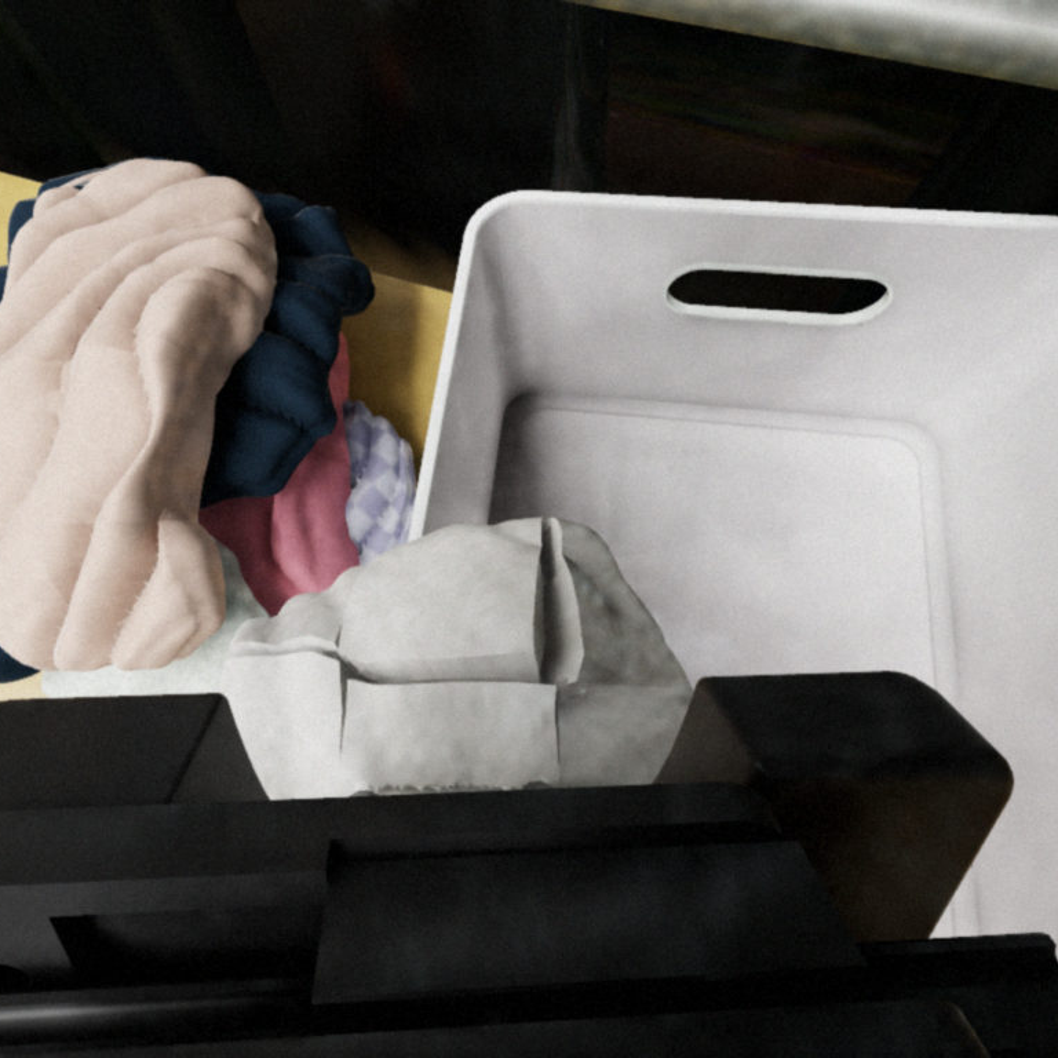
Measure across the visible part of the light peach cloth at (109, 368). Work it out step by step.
Actual size ≈ 24.5 cm
Edge pixels: (64, 670), (142, 158)
Apparent size = √((142 - 64)² + (670 - 158)²) = 518 px
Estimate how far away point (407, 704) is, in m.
0.14
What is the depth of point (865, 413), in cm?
40.0
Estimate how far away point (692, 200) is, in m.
0.27
